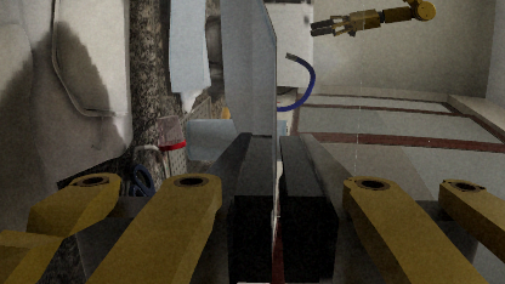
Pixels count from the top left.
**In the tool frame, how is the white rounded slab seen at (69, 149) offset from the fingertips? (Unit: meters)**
Left 0.238 metres, down 0.038 metres, forward 0.233 metres.

